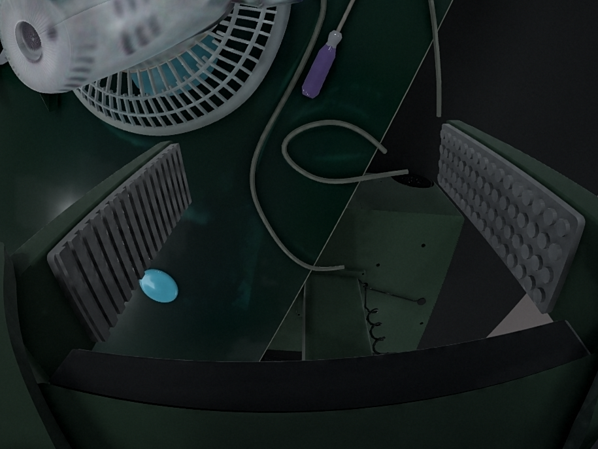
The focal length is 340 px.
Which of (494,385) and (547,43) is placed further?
(547,43)

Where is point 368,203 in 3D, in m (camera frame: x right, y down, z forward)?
(0.177, -0.052, 0.836)

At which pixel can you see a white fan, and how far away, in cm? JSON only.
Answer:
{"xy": [125, 4], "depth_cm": 11.3}

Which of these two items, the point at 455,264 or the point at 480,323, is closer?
the point at 455,264

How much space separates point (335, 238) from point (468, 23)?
2.635 feet

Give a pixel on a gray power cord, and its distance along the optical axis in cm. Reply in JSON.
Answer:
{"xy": [303, 63], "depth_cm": 26.4}

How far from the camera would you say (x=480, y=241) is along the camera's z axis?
1.230 m

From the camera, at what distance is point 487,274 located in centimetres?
131.4

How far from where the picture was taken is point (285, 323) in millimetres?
1003

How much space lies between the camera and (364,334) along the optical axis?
0.710 m

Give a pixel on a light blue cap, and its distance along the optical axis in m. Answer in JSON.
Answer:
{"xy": [168, 290], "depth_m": 0.392}

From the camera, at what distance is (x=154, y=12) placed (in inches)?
4.81

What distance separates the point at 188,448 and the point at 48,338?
0.142ft

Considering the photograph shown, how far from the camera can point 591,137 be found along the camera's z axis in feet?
3.213

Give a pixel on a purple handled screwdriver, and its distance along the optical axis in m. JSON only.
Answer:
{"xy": [325, 58], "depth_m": 0.252}

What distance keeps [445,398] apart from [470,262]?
145.4 cm

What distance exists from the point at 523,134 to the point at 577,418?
1315 millimetres

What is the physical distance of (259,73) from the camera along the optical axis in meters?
0.249

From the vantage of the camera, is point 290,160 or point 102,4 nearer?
point 102,4

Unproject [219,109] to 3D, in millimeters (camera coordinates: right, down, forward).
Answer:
(-67, -96, 264)

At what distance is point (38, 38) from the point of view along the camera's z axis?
11.1 cm
